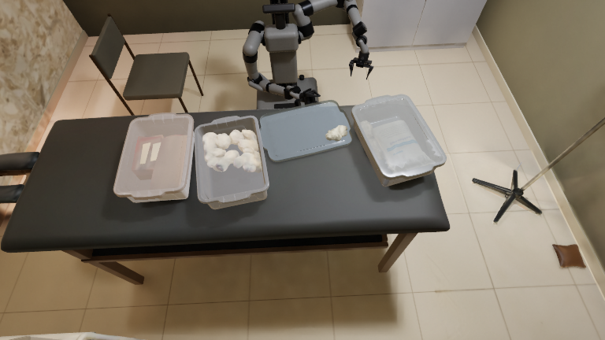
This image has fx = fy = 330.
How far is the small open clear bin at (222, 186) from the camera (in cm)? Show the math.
Actual span ≈ 27.6 cm
Edge pixels: (195, 167), (264, 155)
Span in the image = sqrt((264 - 195)^2 + (167 - 155)^2) = 70 px
Distance = focal length * actual span / span in the image = 330 * 27.6 / 70 = 130.1 cm
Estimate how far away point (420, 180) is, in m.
1.368
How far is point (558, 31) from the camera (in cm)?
210.0
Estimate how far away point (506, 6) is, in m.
2.597
